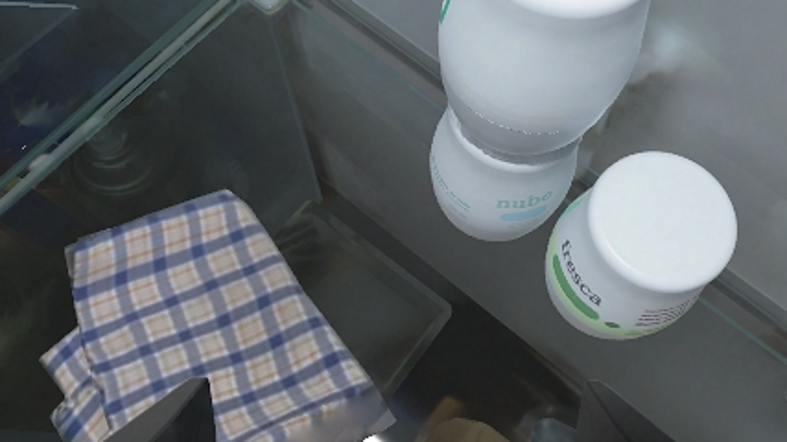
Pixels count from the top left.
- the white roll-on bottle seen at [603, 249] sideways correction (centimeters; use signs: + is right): +6.0
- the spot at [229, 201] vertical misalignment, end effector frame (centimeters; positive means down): +5.3
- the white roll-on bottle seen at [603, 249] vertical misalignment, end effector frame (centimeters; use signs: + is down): +3.1
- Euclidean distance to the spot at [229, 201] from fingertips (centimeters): 19.8
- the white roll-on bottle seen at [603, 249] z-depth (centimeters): 22.5
